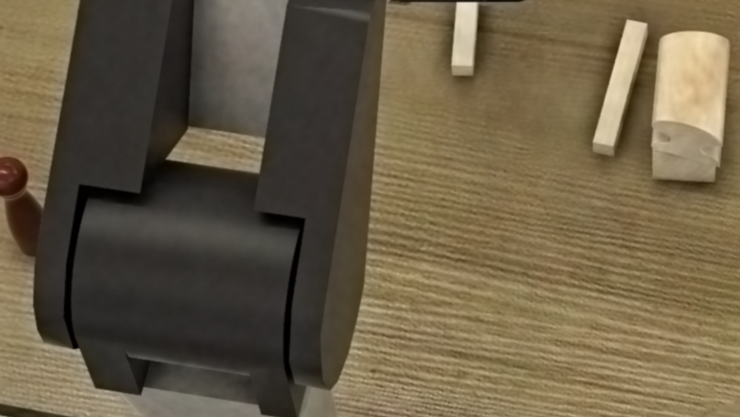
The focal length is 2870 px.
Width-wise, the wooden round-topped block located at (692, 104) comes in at 3 cm.
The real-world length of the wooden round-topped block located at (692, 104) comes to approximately 6 cm.
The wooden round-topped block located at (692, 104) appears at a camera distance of 130 cm.
